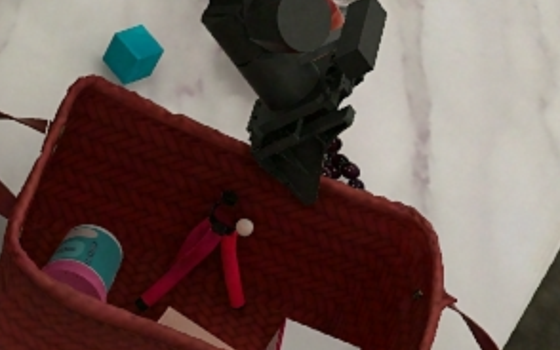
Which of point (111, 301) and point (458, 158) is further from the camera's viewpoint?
point (458, 158)

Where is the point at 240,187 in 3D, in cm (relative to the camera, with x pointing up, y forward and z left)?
(-1.1, 196.2, 3.6)

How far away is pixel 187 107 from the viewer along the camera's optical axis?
219.5cm

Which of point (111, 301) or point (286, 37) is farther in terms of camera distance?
point (111, 301)

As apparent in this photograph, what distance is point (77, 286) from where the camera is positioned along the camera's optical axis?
1895mm

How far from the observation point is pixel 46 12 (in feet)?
7.236

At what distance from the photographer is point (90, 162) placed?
77.40 inches

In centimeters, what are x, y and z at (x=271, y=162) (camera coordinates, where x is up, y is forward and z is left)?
(1.1, 191.2, 0.8)

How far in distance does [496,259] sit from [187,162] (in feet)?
1.406

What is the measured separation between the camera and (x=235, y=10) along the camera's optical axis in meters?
1.817

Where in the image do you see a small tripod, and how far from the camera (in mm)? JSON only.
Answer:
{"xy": [206, 238], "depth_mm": 1958}

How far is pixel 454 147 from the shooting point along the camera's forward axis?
2.326 meters

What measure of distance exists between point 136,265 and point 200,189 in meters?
0.104

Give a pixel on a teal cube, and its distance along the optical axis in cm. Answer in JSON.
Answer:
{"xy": [124, 54], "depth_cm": 216.1}

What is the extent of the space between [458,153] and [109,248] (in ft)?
1.733

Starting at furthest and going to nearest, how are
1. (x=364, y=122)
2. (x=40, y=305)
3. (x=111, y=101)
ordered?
(x=364, y=122) → (x=111, y=101) → (x=40, y=305)

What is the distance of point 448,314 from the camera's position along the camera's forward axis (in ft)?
7.037

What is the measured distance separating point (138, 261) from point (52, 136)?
0.746ft

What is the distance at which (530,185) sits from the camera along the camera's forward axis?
2336 mm
